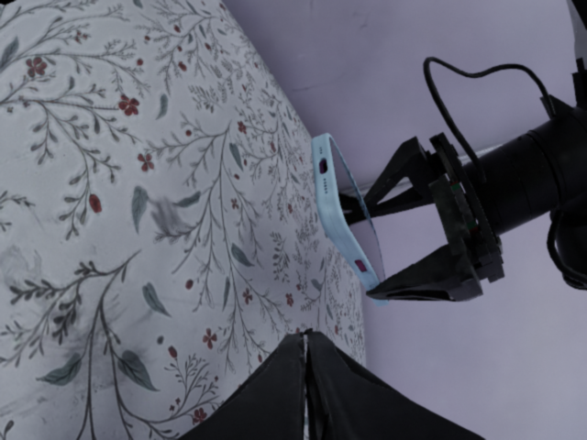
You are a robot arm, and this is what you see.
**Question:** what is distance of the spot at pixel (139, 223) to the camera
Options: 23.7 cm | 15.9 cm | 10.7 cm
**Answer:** 15.9 cm

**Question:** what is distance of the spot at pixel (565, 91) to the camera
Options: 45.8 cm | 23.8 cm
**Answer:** 45.8 cm

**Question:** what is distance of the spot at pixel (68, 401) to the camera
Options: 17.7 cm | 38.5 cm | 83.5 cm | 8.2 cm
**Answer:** 8.2 cm

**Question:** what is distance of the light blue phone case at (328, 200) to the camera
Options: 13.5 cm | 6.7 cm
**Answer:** 13.5 cm

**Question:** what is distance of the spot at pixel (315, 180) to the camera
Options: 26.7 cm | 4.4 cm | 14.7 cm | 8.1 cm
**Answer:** 14.7 cm

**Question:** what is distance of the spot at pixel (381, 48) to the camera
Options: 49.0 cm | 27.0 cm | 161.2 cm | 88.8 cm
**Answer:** 49.0 cm

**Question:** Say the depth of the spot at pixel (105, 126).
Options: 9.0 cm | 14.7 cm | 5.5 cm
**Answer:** 14.7 cm

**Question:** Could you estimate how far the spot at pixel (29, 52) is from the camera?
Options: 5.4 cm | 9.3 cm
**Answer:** 9.3 cm

